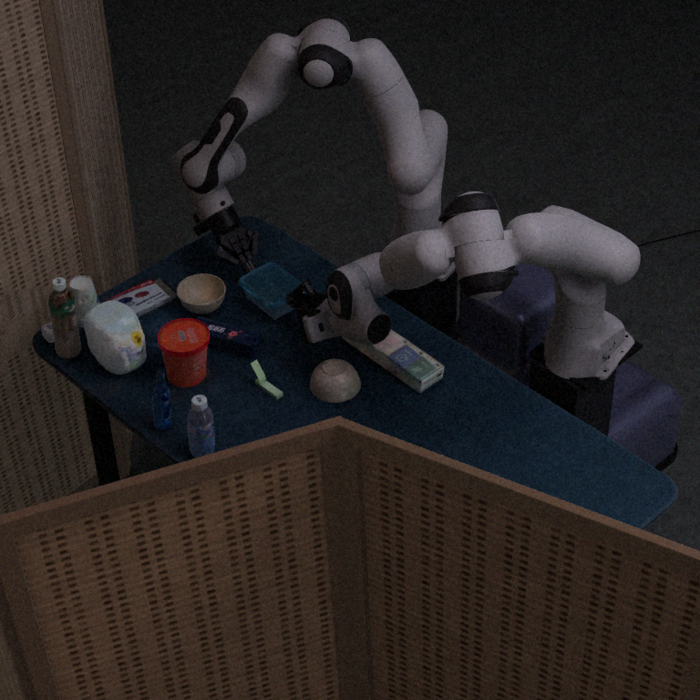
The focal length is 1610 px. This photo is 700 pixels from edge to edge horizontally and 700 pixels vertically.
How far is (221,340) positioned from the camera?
3.704m

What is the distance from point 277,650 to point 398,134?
1.513 metres

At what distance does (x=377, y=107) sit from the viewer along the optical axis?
3.612 m

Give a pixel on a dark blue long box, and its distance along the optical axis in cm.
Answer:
(229, 334), 371.0 cm

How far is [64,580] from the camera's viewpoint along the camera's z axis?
7.212 ft

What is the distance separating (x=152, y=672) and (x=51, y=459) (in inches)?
74.79

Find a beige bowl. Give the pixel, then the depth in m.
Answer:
(202, 298), 3.863 m

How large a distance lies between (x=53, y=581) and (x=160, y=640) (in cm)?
23.9

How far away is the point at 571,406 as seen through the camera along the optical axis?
12.001ft

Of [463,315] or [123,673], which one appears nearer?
[123,673]

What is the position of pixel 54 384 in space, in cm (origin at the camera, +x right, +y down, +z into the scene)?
(-75.5, 8.7, 410.1)

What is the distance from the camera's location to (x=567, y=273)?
348.9 centimetres

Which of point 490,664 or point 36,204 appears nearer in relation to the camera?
point 490,664

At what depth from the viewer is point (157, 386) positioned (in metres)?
3.470

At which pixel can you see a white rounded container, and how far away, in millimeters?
(111, 347), 3602 millimeters

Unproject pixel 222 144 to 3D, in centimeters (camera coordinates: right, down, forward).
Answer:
(-29.0, -46.9, 366.5)

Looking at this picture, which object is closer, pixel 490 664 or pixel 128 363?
pixel 490 664

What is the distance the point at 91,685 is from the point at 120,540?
30.8 cm

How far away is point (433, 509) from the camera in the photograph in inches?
87.31

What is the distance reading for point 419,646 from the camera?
8.016ft

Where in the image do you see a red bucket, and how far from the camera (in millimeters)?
[190, 366], 3598 millimeters
